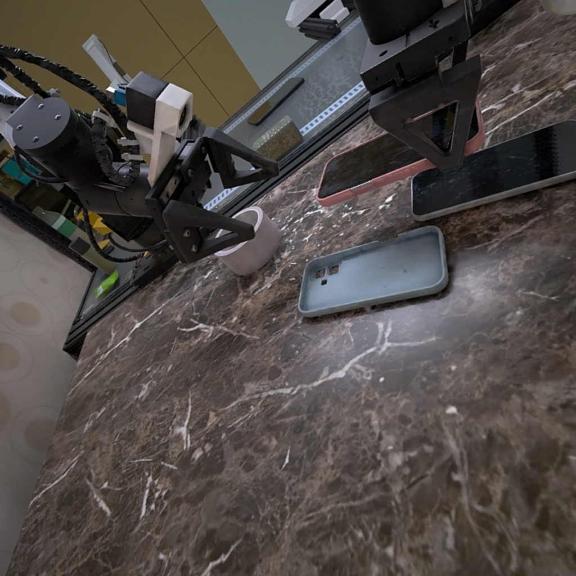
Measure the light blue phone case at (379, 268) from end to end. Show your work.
Actual size ≈ 15.4 cm
Edge pixels: (301, 284), (446, 256)
Size in the image = √((446 - 301)² + (284 - 256)²) = 148 px
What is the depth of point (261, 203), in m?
0.599
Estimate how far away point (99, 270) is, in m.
0.899
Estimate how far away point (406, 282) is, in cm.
32.2
